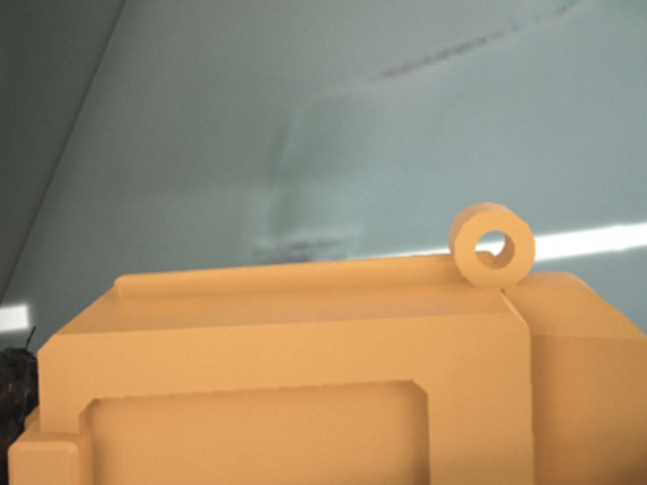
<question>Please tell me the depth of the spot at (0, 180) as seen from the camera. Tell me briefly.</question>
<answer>Roughly 19cm.</answer>
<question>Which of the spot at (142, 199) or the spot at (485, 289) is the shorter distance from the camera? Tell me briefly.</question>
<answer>The spot at (485, 289), I think.</answer>
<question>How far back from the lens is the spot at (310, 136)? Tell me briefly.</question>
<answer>26cm or so.</answer>
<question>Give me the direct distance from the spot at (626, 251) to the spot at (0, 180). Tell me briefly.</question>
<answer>Around 19cm, point to point.</answer>
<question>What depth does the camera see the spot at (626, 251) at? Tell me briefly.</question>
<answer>Maybe 27cm.</answer>
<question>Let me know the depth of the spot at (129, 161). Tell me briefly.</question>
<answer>Close to 25cm.</answer>
